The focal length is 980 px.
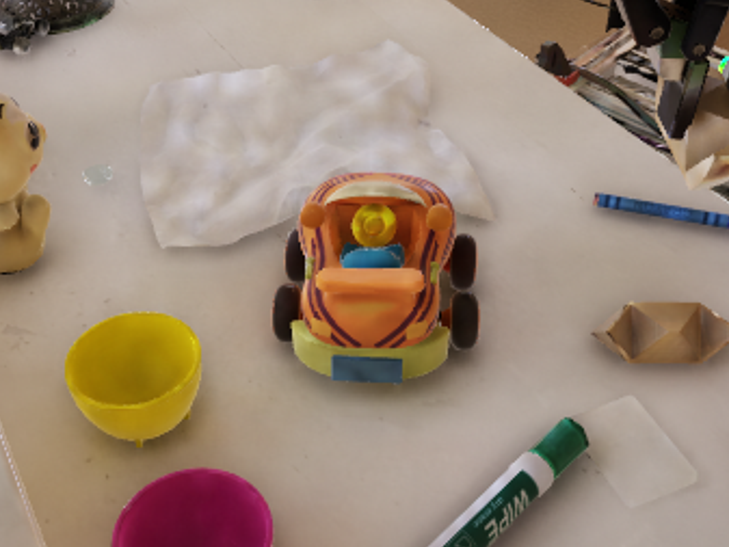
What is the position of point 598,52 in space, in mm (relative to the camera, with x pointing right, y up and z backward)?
(256, 242, -1073)

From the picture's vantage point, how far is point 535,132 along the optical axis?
2.037 feet

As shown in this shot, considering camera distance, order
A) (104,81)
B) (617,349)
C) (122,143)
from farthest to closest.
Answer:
(104,81)
(122,143)
(617,349)

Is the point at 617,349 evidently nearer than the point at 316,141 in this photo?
Yes

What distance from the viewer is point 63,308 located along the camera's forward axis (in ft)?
1.638

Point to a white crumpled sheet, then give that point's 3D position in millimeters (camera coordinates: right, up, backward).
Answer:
[210,158], at (-93, 69, -588)

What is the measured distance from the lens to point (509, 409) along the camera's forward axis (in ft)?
1.477

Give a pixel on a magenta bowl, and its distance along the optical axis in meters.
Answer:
[167,528], 0.389 meters

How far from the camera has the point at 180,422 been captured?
1.455 feet

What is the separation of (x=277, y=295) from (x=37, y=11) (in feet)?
1.337

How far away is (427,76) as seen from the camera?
2.097 feet

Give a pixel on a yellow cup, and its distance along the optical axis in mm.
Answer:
(128,357), 457 mm

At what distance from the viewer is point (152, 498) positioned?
0.379 m

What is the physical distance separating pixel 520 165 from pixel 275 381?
0.223 m

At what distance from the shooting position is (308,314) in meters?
0.441

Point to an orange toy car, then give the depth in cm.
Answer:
(362, 308), 43.1 cm

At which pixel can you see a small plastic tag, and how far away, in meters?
[645, 459], 0.428 meters

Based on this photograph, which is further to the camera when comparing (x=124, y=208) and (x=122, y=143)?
(x=122, y=143)

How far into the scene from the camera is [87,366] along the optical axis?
44.2 centimetres

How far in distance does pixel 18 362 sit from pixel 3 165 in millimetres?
95

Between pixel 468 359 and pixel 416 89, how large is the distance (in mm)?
230

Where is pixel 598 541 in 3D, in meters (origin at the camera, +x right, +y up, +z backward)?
(0.094, -0.108, -0.399)
